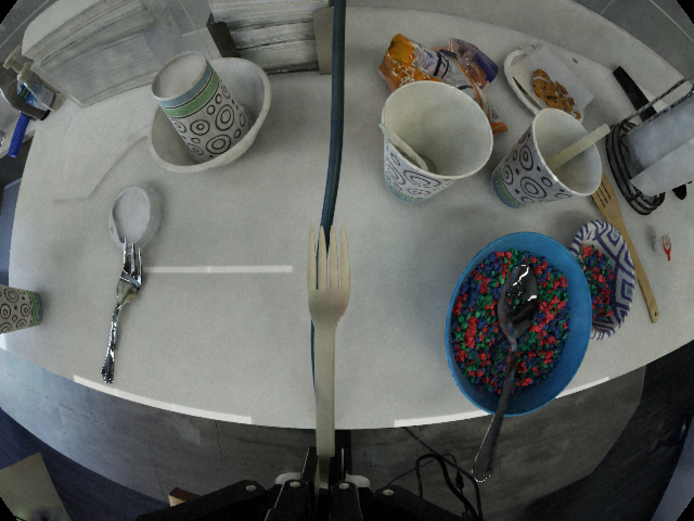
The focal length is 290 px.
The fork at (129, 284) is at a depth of 11.5 in.
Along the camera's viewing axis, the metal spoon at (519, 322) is 10.2 in out.
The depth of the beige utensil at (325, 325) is 5.8 in.
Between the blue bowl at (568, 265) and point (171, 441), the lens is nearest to the blue bowl at (568, 265).
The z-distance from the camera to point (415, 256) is 11.7 in.
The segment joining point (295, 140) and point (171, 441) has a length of 61.1 in.
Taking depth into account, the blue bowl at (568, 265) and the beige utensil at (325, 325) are 10.1 in apart.
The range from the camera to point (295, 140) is 12.2 in.
